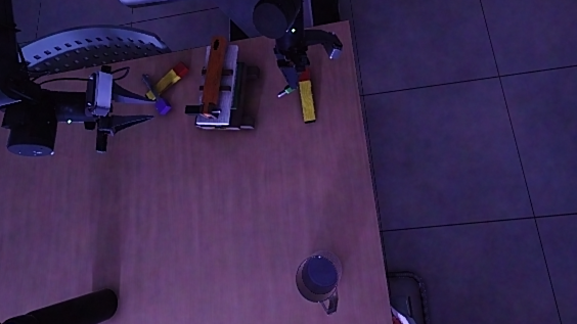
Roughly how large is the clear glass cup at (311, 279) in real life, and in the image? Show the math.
Real span ≈ 8.3 cm
Endpoints: (295, 278), (338, 283)
Span in pixels = √((338 - 295)² + (283 - 278)²) = 43 px
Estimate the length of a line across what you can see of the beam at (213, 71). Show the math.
Real span ≈ 18.9 cm
Endpoints: (206, 116), (219, 35)
Span in pixels = √((219 - 206)² + (116 - 35)²) = 82 px
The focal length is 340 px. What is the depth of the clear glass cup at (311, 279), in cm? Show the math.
Depth = focal length · real span / span in pixels = 340 · 8.3 / 43 = 65.6 cm
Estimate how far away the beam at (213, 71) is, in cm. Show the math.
Depth = focal length · real span / span in pixels = 340 · 18.9 / 82 = 78.4 cm
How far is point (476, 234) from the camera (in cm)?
135.0
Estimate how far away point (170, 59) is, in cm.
88.4
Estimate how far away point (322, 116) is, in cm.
78.5
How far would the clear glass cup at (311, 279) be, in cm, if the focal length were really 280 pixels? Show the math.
Depth = focal length · real span / span in pixels = 280 · 8.3 / 43 = 54.0 cm
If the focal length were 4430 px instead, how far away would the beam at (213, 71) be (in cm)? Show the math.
Depth = focal length · real span / span in pixels = 4430 · 18.9 / 82 = 1021.1 cm
